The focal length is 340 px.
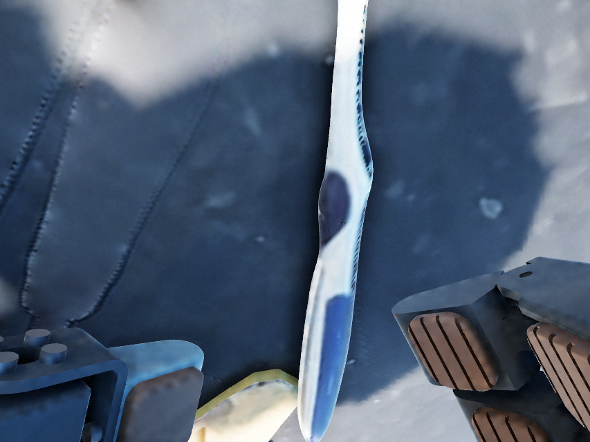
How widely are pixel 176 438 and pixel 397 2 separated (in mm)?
114

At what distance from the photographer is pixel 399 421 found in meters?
0.161

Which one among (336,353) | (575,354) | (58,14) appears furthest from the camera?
(336,353)

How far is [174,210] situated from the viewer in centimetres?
9.1

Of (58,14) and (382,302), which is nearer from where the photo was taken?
(58,14)

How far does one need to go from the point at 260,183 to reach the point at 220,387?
8.1 cm

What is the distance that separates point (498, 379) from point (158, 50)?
0.334ft

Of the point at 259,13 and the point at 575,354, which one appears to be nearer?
the point at 575,354

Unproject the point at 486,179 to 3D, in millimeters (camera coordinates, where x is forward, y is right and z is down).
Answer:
(111, 62, -14)

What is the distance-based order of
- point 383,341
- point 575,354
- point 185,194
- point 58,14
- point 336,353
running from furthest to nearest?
point 383,341, point 336,353, point 185,194, point 58,14, point 575,354

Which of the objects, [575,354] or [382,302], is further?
[382,302]

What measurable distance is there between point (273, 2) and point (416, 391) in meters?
0.160

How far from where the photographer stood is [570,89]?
10.4 cm

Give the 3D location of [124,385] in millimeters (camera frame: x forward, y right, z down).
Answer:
(64, -33, 32)

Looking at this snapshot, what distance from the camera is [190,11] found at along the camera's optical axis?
0.073 meters

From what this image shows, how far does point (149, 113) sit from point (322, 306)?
7.1cm

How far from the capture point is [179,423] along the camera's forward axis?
7.4 centimetres

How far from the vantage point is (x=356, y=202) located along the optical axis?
8.8 cm

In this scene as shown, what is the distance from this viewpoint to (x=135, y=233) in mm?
91

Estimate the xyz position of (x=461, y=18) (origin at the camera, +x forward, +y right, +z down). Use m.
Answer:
(0.087, 0.043, -0.052)

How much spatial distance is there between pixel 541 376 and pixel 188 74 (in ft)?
0.355

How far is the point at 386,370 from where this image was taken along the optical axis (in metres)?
0.142

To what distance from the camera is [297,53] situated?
8.1cm
